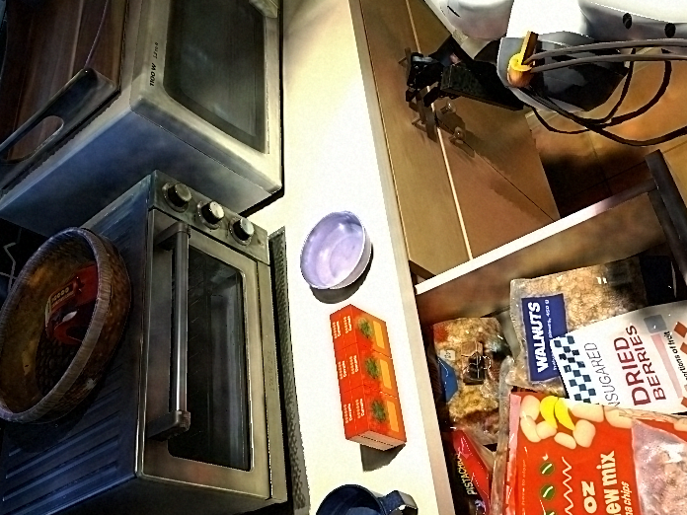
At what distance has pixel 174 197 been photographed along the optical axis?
3.019 feet

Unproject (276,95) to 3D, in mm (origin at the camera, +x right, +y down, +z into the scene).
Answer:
(-117, -285, 1202)

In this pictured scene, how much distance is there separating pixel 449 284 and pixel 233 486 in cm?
39.1

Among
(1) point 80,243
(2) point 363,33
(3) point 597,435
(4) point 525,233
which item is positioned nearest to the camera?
(3) point 597,435

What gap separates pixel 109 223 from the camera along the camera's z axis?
954 millimetres

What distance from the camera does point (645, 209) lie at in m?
0.845

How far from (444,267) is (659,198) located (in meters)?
0.344

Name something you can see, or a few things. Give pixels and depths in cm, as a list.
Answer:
- light purple bowl (347,255): 98.6 cm
- red currant boxes (358,363): 80.8 cm
- round brown container (49,369): 89.9 cm
- wooden tray (86,54): 108.9 cm

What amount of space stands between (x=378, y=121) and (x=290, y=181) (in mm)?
175

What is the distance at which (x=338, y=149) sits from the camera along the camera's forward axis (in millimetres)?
1090

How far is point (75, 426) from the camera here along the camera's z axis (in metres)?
0.820

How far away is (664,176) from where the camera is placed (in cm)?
78.2

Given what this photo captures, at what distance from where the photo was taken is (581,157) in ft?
6.167

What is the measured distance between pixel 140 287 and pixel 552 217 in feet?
3.776

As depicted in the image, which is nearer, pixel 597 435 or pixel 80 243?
pixel 597 435

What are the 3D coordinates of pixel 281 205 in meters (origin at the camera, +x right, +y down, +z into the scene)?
(-0.102, -0.085, 1.130)

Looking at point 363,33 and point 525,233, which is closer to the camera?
point 363,33

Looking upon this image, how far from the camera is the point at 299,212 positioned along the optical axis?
1.095 meters
